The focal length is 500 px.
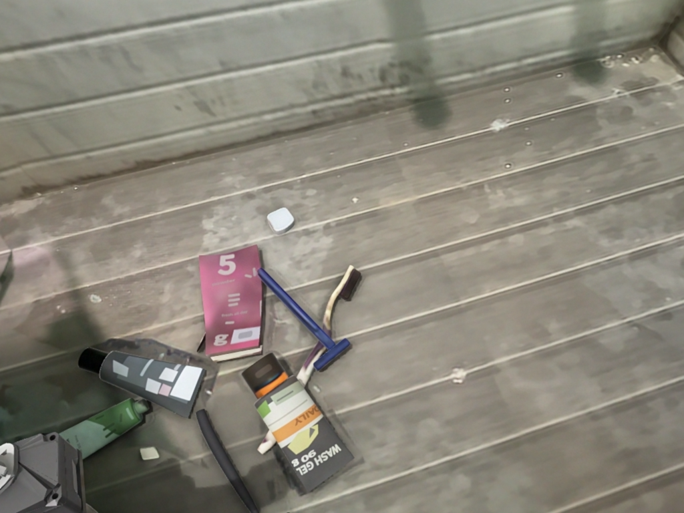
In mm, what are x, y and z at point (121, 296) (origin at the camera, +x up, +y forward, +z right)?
(-40, 503, -220)

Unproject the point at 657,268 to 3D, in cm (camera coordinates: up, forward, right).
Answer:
(-1.2, 51.3, 32.2)

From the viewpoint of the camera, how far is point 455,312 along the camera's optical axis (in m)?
0.494

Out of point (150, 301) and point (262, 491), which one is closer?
point (262, 491)

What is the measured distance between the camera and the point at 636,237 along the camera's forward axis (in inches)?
20.81

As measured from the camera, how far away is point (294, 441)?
41.5cm

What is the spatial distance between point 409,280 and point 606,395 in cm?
20.7

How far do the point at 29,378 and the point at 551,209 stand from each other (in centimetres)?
54.9

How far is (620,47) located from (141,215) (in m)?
0.618

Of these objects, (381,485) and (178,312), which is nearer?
(381,485)

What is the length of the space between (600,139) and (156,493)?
1.939 ft

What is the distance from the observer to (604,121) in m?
0.598

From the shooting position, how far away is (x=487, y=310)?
0.495 m

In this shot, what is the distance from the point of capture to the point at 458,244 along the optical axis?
1.733ft

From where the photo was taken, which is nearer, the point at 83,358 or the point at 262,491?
the point at 262,491

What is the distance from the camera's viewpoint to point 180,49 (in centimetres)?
44.8

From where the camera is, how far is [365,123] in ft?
1.972
